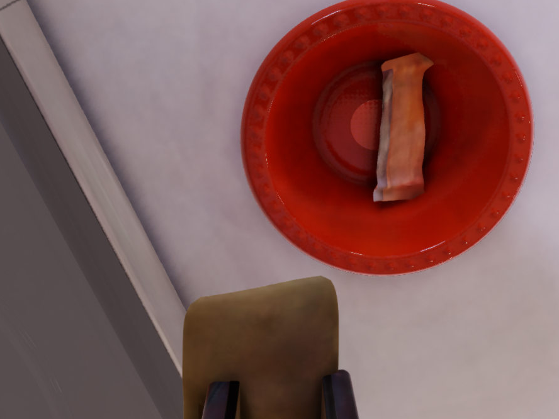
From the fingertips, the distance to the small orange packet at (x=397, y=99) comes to nine inches.
